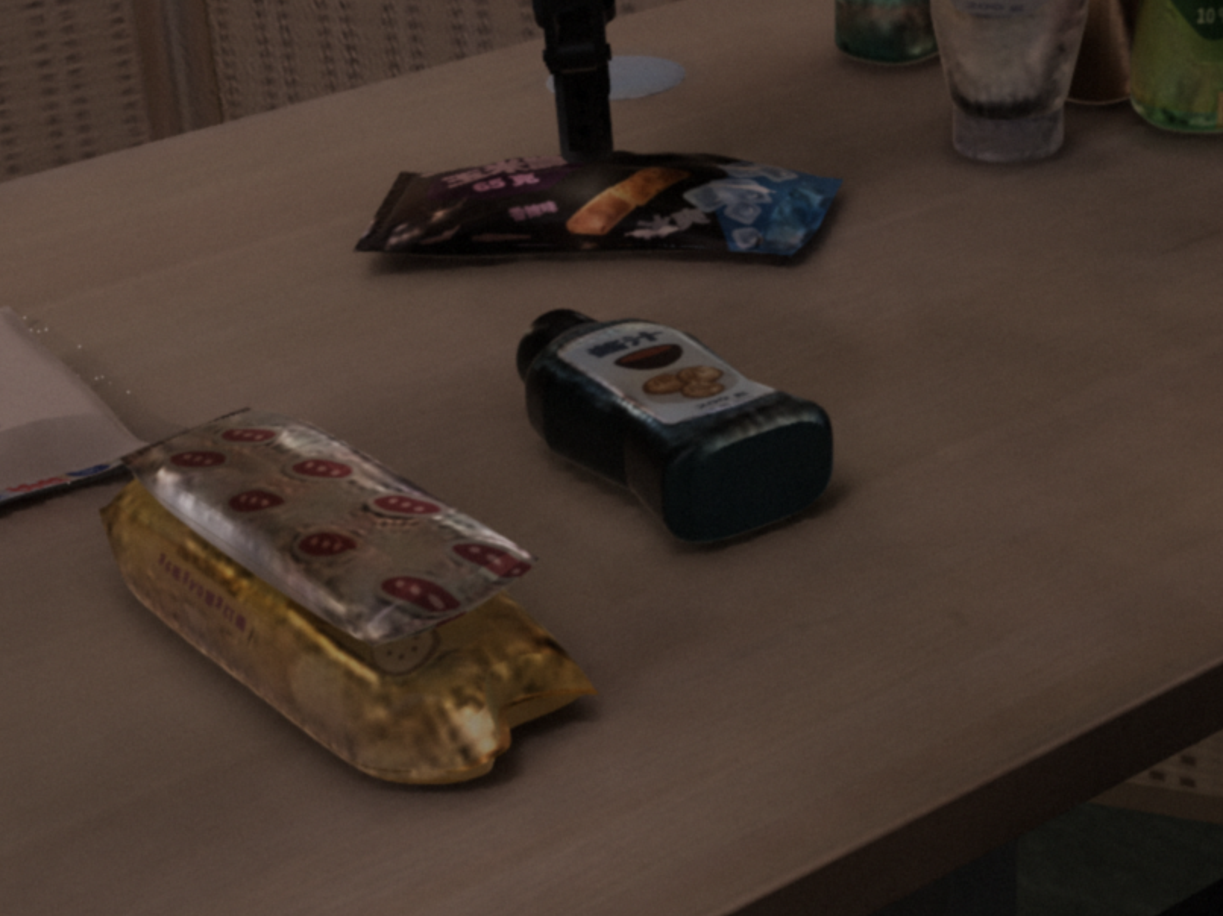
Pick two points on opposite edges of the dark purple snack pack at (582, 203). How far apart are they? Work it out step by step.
True size ≈ 20.3 cm
Edges: (381, 205), (831, 201)
Size in pixels = sqrt((831 - 381)^2 + (205 - 201)^2) = 450 px
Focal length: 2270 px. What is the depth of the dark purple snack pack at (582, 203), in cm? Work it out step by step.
Distance = focal length * true size / size in pixels = 2270 * 20.3 / 450 = 102.4 cm
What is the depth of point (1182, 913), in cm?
53.2
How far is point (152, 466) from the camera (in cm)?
71.8
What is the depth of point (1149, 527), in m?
0.734
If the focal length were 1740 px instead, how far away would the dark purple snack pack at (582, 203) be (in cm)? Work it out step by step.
Distance = focal length * true size / size in pixels = 1740 * 20.3 / 450 = 78.5 cm
